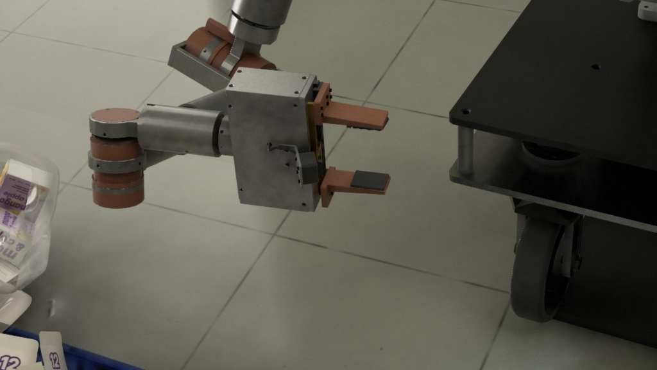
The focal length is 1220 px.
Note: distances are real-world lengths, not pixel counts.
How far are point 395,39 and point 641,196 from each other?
0.979 meters

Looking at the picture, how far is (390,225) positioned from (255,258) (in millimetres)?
223

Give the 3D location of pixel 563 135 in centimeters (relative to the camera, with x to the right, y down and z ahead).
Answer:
(28.1, -6.0, 145.8)

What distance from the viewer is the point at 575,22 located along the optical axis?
1665 millimetres

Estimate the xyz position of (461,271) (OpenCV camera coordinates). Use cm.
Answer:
(20.2, 13.1, 184.7)

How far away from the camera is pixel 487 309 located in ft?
5.835

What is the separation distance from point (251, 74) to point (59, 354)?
1.766ft

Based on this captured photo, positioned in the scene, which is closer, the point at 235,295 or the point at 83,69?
the point at 235,295

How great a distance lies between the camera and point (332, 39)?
2.411 meters

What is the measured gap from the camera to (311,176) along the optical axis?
1.203 metres

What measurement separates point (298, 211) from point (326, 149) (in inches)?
6.90

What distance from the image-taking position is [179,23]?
249.9 cm

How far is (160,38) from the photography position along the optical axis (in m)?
2.457

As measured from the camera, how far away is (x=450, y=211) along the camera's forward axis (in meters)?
1.963

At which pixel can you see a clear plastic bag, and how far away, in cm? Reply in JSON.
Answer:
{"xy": [18, 257], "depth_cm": 158.0}

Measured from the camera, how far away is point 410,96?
2.234 meters

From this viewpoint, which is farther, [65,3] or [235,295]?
[65,3]

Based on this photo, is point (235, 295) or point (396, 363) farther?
point (235, 295)
